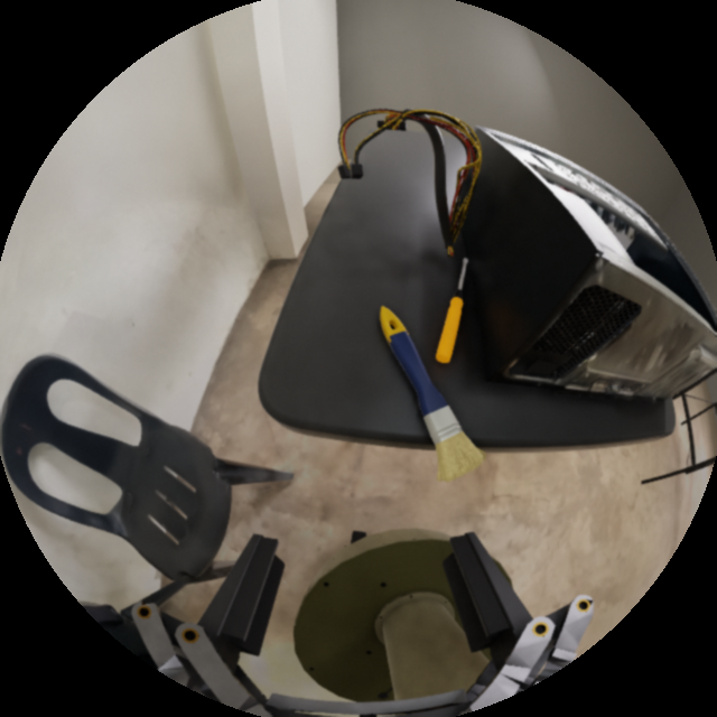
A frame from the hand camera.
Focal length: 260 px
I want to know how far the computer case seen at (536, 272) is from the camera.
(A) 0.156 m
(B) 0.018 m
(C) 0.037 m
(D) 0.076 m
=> A
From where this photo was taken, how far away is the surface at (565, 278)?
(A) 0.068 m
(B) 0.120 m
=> B
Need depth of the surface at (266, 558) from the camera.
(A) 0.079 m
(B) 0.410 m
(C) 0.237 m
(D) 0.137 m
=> A
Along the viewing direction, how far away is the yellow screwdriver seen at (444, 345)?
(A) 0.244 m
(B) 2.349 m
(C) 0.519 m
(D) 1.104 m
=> A
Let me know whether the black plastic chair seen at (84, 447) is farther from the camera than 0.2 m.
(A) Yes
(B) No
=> A
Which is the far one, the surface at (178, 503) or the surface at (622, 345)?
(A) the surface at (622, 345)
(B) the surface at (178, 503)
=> B
